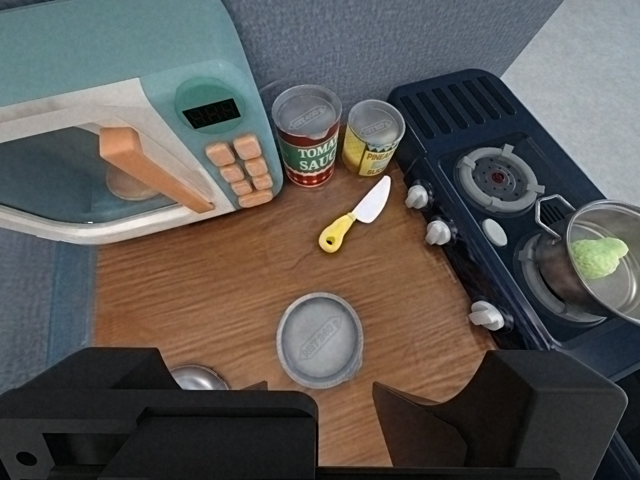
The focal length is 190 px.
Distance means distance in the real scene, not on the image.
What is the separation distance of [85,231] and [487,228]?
39.6 centimetres

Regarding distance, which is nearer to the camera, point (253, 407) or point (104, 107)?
point (253, 407)

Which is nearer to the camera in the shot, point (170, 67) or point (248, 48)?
point (170, 67)

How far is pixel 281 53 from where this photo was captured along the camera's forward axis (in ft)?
0.638

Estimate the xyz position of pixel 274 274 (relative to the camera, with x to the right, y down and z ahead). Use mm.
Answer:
(-51, 39, 217)

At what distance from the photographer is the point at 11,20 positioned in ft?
0.396

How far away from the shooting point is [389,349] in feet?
0.646

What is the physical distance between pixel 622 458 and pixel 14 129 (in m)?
0.436

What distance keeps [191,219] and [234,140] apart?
4.83 inches

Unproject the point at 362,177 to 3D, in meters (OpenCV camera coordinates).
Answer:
(0.056, -0.083, 0.258)

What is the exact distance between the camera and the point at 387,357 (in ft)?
0.639

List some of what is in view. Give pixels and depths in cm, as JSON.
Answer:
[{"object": "tomato sauce can", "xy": [302, 169], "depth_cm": 21.7}, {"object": "toy knife", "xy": [374, 201], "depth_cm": 24.2}, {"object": "stove knob", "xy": [488, 314], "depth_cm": 18.1}]

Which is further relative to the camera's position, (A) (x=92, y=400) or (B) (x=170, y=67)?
(B) (x=170, y=67)

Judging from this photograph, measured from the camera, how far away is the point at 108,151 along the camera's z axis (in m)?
0.110

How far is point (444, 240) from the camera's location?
0.209 metres

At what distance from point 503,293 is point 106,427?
25.1 centimetres

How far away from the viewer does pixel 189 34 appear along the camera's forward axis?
11.4 cm

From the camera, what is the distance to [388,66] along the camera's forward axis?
0.785 feet
